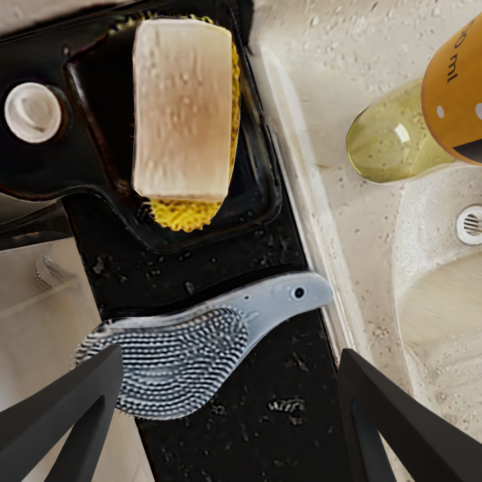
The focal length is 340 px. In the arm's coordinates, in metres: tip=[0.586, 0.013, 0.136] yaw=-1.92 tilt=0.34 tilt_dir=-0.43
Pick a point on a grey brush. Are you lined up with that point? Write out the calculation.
Grey brush: pixel (216, 330)
Where the gripper would land: (233, 276)
Offset right in the picture ≈ -0.008 m
Offset up in the picture ≈ -0.030 m
Picture right, in the arm's axes = (cos(yaw), sin(yaw)) = (cos(-1.92), sin(-1.92)) = (-0.342, -0.940)
Picture up, in the arm's axes = (-sin(yaw), cos(yaw)) = (0.940, -0.342)
Move = offset right × picture right + offset up × picture up = -0.008 × (-0.342, -0.940) + (-0.030) × (0.940, -0.342) = (-0.025, 0.018) m
Target = tip + move = (0.586, 0.013) + (-0.025, 0.018) = (0.561, 0.031) m
Length of the move = √((-0.025)² + 0.018²) = 0.031 m
Lined up (within 0.02 m)? 0.031 ≥ 0.02, so no
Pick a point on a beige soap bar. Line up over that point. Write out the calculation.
Beige soap bar: pixel (165, 158)
Where the gripper would land: (233, 276)
Offset right in the picture ≈ -0.035 m
Offset up in the picture ≈ 0.071 m
Picture right, in the arm's axes = (cos(yaw), sin(yaw)) = (cos(-1.92), sin(-1.92)) = (-0.342, -0.940)
Picture up, in the arm's axes = (-sin(yaw), cos(yaw)) = (0.940, -0.342)
Move = offset right × picture right + offset up × picture up = -0.035 × (-0.342, -0.940) + 0.071 × (0.940, -0.342) = (0.079, 0.009) m
Target = tip + move = (0.586, 0.013) + (0.079, 0.009) = (0.665, 0.022) m
Length of the move = √(0.079² + 0.009²) = 0.080 m
Lined up before moving (within 0.02 m)? 0.080 ≥ 0.02, so no
